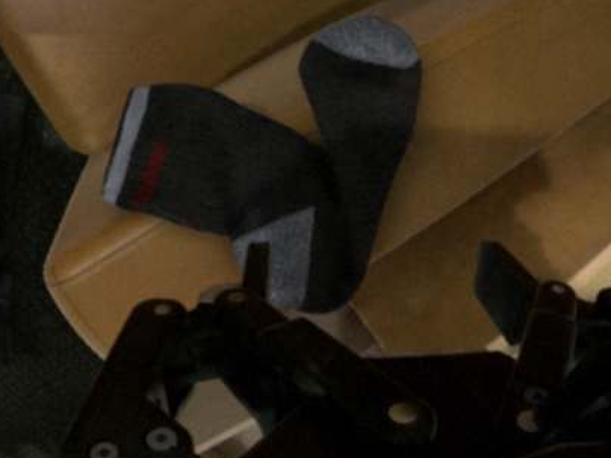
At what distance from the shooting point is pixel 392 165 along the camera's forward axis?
0.790ft

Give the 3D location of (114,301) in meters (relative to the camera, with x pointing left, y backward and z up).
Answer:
(0.103, -0.236, -0.039)

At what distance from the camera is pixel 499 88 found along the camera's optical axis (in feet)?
0.880

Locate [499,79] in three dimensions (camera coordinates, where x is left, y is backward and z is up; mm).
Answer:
(-122, -266, 92)

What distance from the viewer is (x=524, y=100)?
0.911 feet

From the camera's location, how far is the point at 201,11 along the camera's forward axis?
15.84 inches

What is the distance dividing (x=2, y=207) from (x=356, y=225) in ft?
2.546

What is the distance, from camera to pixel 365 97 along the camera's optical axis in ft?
0.750

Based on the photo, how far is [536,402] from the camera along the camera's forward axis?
7.1cm

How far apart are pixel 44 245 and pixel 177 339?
91.3 centimetres

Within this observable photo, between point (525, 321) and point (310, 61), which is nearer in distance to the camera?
point (525, 321)

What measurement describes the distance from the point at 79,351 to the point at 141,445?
1.063m

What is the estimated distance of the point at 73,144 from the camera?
42.8 cm

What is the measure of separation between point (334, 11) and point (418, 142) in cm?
26.8

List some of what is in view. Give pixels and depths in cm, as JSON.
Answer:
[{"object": "dark grey socks", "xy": [334, 207], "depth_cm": 24.4}]

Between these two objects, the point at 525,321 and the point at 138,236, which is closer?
the point at 525,321

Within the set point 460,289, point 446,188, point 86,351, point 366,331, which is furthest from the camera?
point 86,351

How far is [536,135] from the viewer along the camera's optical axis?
0.292m
